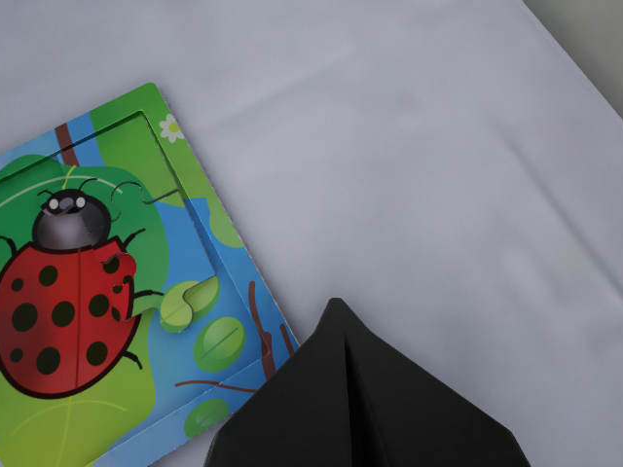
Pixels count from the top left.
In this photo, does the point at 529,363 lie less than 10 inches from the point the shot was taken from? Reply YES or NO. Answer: YES
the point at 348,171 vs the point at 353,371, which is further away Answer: That would be the point at 348,171.
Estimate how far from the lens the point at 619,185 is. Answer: The camera is 5.5 inches from the point at 619,185.
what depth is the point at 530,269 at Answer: Estimated at 5.3 inches.
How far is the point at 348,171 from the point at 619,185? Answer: Looks like 4.8 inches.
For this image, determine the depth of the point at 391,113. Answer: It's roughly 6.0 inches from the lens.
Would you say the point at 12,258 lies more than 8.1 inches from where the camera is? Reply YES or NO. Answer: NO
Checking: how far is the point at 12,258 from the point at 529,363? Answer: My estimate is 8.6 inches.
